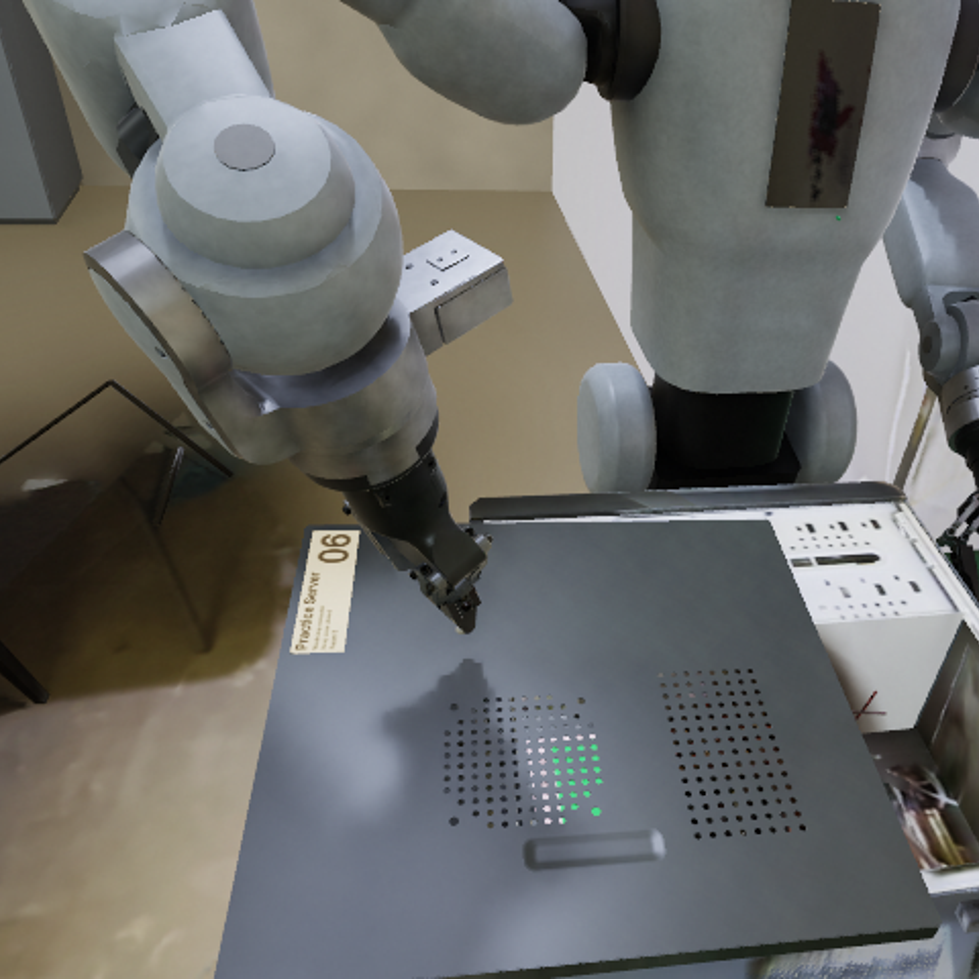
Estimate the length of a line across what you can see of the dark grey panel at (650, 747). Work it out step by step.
Real size ≈ 36.2 cm
Endpoints: (259, 753), (866, 745)
Size in pixels = √((866 − 259)² + (753 − 745)²) = 607 px
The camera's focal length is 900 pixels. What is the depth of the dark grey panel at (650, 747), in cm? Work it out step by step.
Distance = focal length × real size / size in pixels = 900 × 36.2 / 607 = 53.7 cm
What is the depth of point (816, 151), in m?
0.690
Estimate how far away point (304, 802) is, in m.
0.493
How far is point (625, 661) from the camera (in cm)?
59.9
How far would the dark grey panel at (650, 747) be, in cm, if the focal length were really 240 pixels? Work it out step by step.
Distance = focal length × real size / size in pixels = 240 × 36.2 / 607 = 14.3 cm
